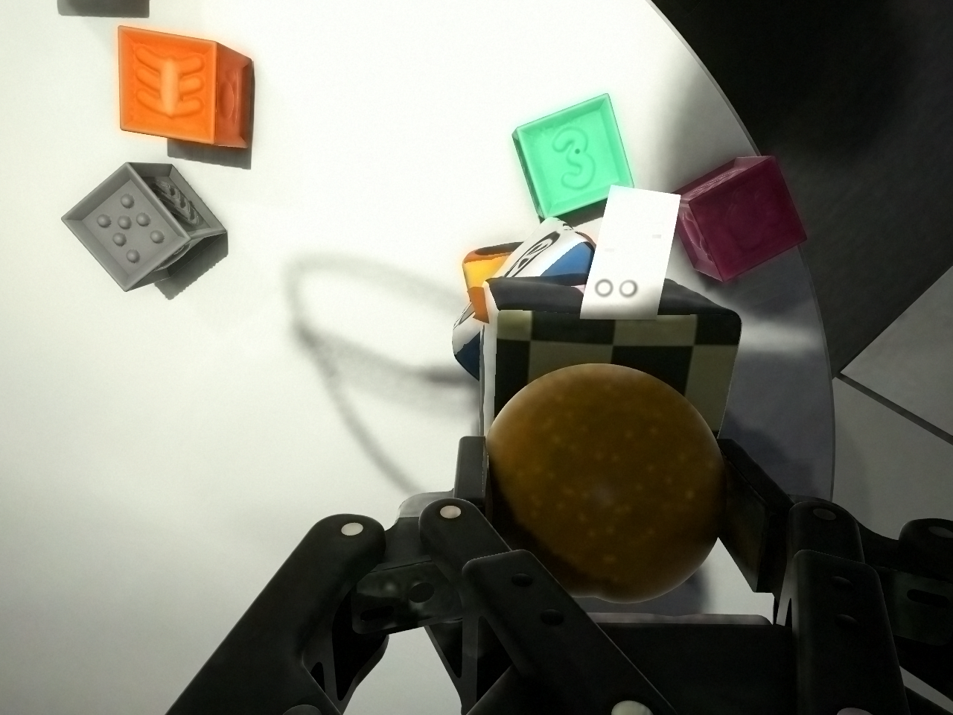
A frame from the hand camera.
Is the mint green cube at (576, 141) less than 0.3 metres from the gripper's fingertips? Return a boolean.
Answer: true
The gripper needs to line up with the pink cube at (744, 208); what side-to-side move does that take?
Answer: right 0.121 metres
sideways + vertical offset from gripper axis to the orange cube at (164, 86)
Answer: left 0.205 metres / up 0.122 metres
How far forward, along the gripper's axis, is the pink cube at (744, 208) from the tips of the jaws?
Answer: roughly 0.212 metres
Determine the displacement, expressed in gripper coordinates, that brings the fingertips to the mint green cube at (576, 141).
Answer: right 0.023 metres / up 0.093 metres / forward 0.213 metres
